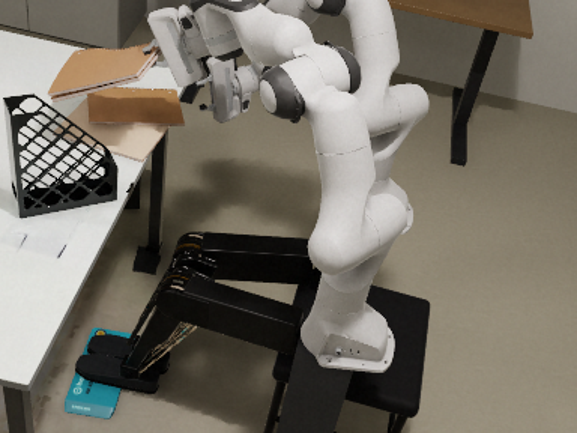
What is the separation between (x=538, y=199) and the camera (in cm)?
357.3

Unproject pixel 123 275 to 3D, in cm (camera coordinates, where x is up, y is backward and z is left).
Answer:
(-21.1, -284.9, 58.6)

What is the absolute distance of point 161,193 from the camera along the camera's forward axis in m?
2.77

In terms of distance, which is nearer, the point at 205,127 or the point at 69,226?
the point at 69,226

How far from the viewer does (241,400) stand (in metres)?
2.52

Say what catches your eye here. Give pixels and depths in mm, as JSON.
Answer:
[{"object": "brown spiral book", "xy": [123, 112], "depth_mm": 2287}, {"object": "spiral notebook", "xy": [83, 66], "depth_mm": 2075}, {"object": "teal box", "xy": [107, 399], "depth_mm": 2432}, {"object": "black book holder", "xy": [29, 208], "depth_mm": 1920}]

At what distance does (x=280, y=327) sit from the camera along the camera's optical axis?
2.04 metres

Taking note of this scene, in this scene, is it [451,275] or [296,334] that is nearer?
[296,334]

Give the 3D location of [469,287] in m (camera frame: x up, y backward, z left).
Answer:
(-0.276, -3.067, -0.699)

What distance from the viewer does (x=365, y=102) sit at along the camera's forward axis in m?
1.96

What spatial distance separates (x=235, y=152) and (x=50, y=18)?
46.70 inches

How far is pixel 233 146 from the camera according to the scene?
352.9 cm

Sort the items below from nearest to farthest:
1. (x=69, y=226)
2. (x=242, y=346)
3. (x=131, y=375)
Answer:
1. (x=69, y=226)
2. (x=131, y=375)
3. (x=242, y=346)

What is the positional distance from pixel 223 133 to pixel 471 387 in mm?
1597

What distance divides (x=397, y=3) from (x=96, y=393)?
1.88 metres

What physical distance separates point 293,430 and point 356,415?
0.56 meters

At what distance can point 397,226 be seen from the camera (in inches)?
65.60

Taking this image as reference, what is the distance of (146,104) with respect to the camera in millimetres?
2340
